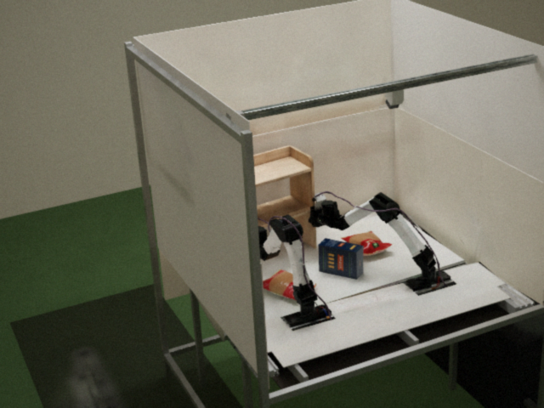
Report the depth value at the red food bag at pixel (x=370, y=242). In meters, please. Roughly 4.40m.
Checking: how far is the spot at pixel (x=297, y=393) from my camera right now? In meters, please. Roughly 3.53m.
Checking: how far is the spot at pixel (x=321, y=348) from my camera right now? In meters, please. Roughly 3.73m.
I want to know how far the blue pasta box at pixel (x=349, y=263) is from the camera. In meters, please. Roughly 4.21m.
